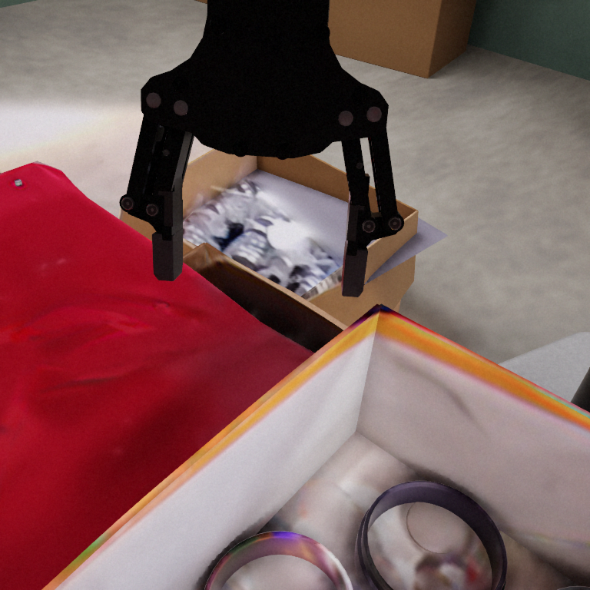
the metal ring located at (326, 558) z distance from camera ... 278 millimetres
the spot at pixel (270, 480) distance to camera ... 283 millimetres
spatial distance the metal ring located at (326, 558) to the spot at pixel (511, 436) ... 106 millimetres
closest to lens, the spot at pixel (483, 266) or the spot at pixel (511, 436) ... The spot at pixel (511, 436)
